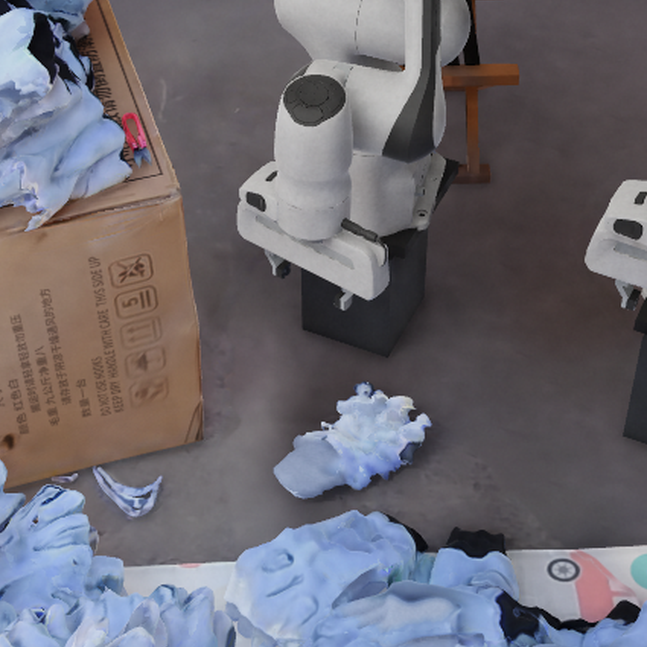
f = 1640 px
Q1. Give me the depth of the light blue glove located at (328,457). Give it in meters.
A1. 2.23 meters

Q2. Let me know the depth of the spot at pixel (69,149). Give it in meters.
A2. 1.93 meters

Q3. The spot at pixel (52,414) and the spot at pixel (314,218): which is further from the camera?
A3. the spot at pixel (52,414)

